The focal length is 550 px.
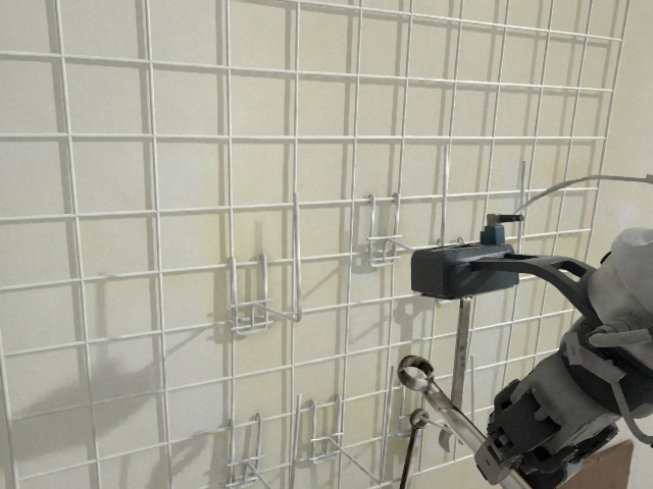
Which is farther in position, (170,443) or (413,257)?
(170,443)

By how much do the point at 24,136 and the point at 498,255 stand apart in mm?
327

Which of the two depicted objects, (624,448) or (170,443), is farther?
(624,448)

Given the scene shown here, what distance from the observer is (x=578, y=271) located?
11.89 inches

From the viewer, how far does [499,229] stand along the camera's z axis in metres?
0.360

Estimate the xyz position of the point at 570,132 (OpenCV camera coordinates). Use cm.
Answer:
(27.6, -12.6, 61.9)

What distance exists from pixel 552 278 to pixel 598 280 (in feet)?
0.075

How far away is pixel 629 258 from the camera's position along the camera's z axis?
0.247 metres

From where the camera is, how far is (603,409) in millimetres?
276

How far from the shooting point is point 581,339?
0.282 m

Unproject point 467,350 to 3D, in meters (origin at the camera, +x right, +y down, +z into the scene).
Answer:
(0.162, 0.122, 0.627)

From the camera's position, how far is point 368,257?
20.70 inches

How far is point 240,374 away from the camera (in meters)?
0.497

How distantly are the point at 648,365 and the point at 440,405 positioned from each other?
0.181 meters

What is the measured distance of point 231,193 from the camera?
45.0 centimetres

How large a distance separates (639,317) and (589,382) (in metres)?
0.051

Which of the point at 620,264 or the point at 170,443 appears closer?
the point at 620,264
